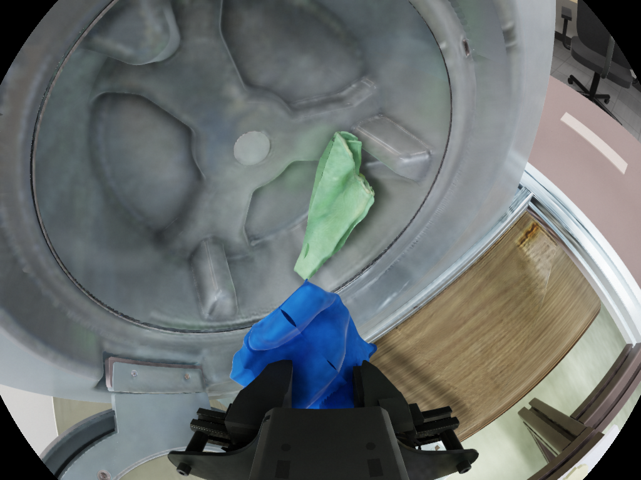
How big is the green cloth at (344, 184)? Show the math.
True span: about 9.6 cm
Edges: (328, 257), (356, 137)
Span in pixels = sqrt((356 - 328)^2 + (257 - 137)^2) = 123 px
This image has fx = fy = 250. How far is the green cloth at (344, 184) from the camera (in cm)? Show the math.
Distance = focal length * true span / span in pixels = 250 * 9.6 / 123 = 19.5 cm
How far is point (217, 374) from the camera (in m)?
0.154
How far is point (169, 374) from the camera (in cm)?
12.5
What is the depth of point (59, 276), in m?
0.062
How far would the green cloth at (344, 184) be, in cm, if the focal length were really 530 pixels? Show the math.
Distance = focal length * true span / span in pixels = 530 * 9.6 / 123 = 41.4 cm
